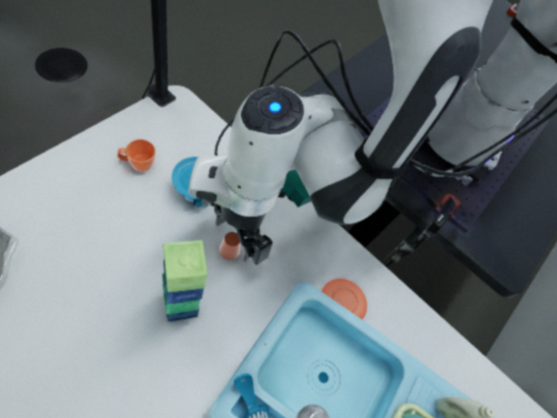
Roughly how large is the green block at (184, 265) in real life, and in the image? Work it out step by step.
Real size ≈ 5.5 cm
Opposite edges: (164, 267), (206, 263)
Apparent size = √((206 - 164)² + (267 - 263)²) = 42 px
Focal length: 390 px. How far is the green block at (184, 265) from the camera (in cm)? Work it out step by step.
Distance = focal length × real size / apparent size = 390 × 5.5 / 42 = 51.1 cm
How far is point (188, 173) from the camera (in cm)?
78.8
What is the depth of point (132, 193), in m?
0.797
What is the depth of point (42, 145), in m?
1.554
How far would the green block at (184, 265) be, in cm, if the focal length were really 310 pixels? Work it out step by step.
Distance = focal length × real size / apparent size = 310 × 5.5 / 42 = 40.6 cm
